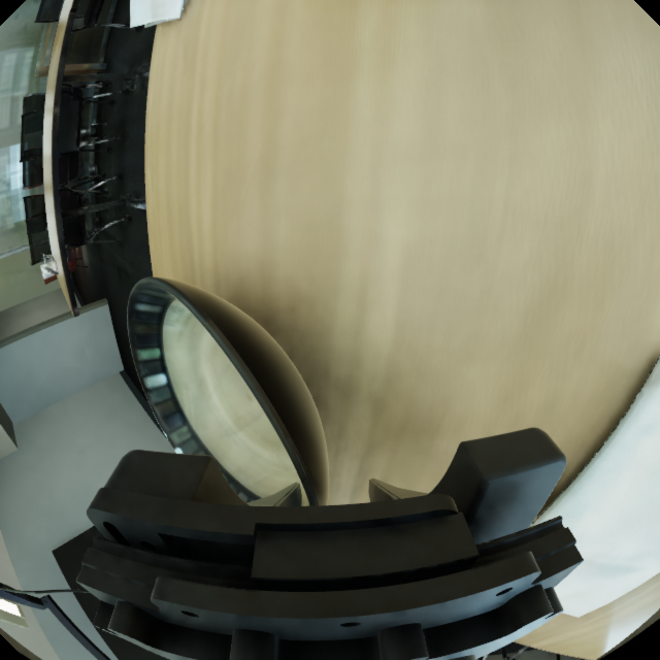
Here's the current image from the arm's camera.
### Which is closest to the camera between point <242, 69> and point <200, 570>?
point <200, 570>

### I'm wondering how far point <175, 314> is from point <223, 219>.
~7.6 cm

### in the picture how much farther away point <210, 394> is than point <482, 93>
~17.2 cm

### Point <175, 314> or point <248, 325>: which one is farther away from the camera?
point <175, 314>

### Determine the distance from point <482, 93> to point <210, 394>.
~27.2 cm

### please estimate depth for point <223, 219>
~18.5 cm

